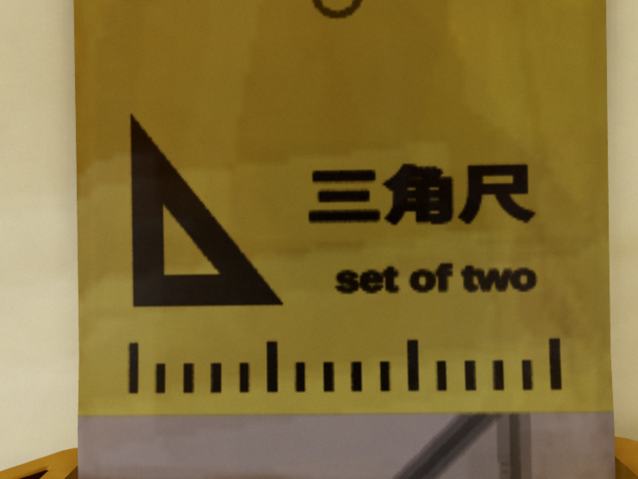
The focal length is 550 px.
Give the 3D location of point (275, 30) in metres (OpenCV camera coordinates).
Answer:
(-0.006, -0.029, 0.077)

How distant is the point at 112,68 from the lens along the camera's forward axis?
0.077 metres

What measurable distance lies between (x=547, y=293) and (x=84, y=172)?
67 millimetres

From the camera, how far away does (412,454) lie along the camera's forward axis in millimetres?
75

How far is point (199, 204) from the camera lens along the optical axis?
0.253ft

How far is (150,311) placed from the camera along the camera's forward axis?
0.077m

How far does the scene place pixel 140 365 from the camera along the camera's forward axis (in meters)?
0.077

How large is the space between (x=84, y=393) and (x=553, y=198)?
2.77 inches

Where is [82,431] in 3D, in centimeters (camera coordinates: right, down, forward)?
(-3.3, 2.7, 7.7)

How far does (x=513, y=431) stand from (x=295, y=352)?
32 millimetres

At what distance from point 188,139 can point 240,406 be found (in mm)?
38

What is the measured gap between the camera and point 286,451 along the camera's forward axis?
76 mm

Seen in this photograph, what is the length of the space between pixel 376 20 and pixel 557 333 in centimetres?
5.0

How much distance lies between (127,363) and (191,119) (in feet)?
0.116

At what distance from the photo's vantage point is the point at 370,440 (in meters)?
0.076

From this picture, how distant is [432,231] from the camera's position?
7.6cm

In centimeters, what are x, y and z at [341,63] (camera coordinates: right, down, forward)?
(0.3, -2.4, 7.7)

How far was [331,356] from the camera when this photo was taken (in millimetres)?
76
